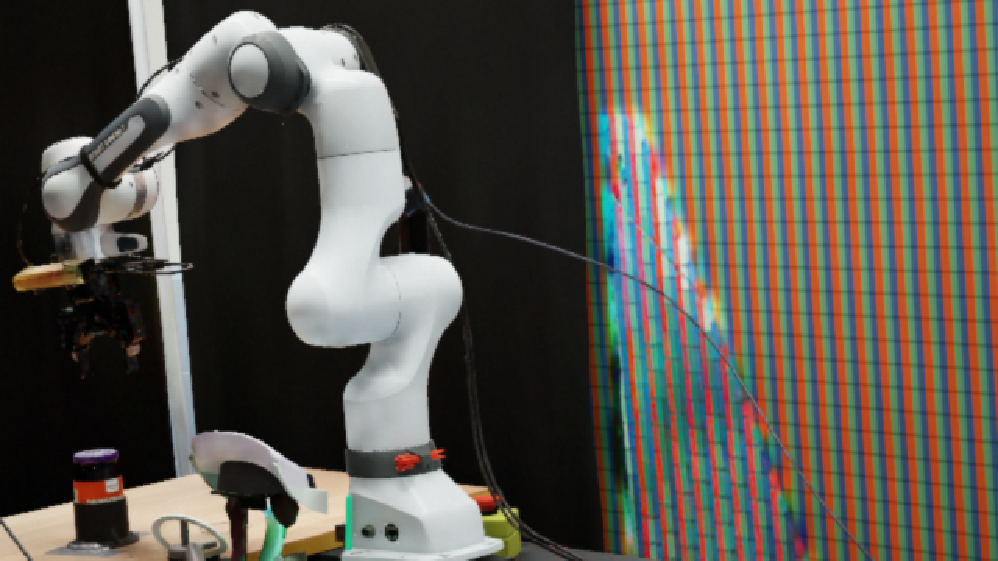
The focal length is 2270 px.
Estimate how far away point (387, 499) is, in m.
2.941
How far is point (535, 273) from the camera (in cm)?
372.6
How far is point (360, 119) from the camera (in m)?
2.941
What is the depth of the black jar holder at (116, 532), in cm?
343.1
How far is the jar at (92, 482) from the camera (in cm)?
335.8
